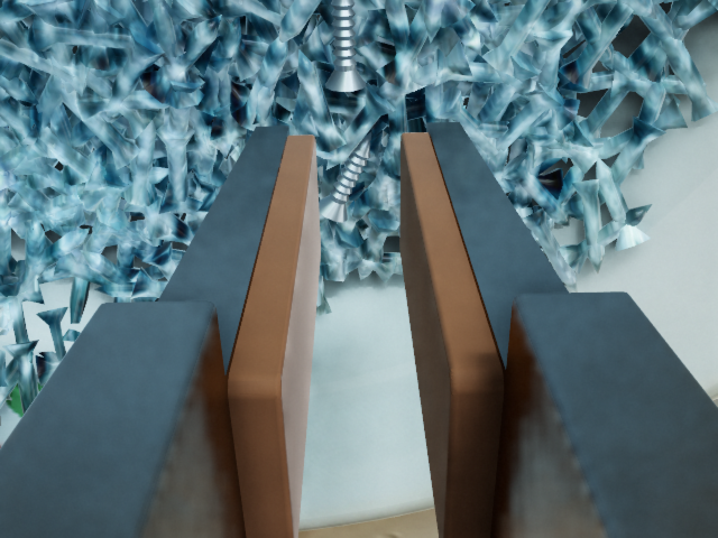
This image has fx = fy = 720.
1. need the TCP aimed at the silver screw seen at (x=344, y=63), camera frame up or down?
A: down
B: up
B: up
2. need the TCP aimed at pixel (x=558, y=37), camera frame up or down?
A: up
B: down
A: up
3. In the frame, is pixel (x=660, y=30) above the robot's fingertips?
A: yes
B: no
A: yes
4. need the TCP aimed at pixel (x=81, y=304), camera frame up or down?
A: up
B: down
B: down
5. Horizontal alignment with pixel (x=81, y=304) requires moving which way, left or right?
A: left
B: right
A: left
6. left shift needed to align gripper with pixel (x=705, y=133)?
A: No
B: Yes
A: No
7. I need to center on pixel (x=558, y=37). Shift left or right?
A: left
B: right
B: right
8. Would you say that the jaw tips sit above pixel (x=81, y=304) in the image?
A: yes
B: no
A: yes
